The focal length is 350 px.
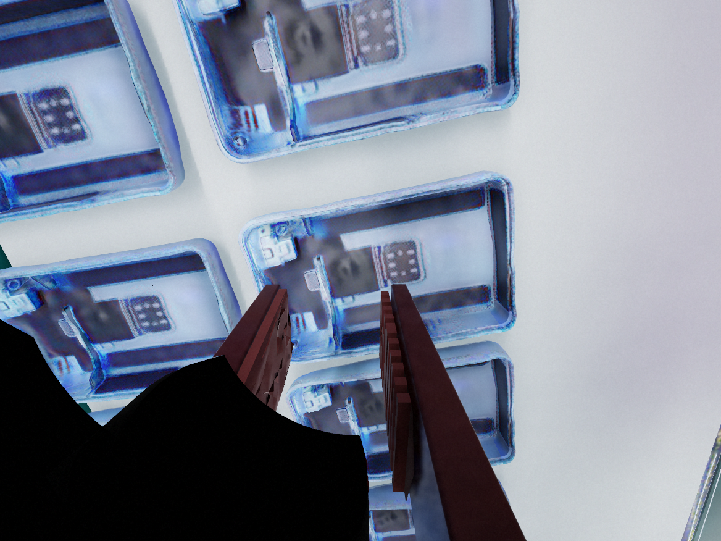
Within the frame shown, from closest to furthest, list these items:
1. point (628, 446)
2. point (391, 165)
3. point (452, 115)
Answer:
point (452, 115)
point (391, 165)
point (628, 446)

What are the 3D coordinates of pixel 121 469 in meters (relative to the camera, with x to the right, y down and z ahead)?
(-0.010, 0.008, 0.014)

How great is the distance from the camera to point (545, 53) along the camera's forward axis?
12.0 cm

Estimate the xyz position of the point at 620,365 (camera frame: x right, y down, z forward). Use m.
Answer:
(0.124, 0.045, 0.168)

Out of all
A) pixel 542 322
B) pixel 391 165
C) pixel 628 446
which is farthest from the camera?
pixel 628 446

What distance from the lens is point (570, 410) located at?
17.9 centimetres

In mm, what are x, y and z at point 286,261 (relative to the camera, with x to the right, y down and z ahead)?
(-29, -4, 136)

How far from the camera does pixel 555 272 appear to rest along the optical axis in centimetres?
15.0

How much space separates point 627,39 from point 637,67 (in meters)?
0.010

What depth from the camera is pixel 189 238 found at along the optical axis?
0.143 metres

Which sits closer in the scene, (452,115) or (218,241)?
(452,115)

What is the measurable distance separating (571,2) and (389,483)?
0.747 ft

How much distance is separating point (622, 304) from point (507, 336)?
0.052 m

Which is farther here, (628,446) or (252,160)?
(628,446)

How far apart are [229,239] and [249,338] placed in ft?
0.284

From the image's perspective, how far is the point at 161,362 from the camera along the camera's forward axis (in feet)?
0.531

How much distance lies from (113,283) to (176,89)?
8.5 cm

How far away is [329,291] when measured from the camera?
0.480 ft

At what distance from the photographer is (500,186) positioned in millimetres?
123

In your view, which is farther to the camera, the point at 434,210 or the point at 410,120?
the point at 434,210

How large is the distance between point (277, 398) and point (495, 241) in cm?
10.4

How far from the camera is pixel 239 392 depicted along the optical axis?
0.64 inches

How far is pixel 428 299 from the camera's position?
0.498 ft
